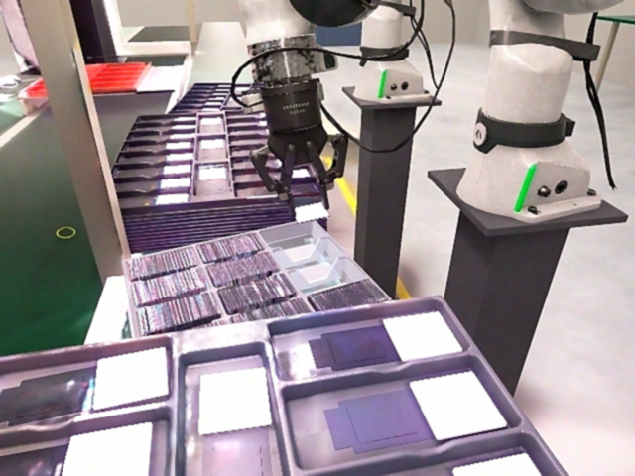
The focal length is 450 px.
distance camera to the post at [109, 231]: 64.1 cm.
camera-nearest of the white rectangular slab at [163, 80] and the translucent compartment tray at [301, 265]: The translucent compartment tray.
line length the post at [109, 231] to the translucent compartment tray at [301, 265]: 27.8 cm.
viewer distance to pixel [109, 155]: 117.3 cm.
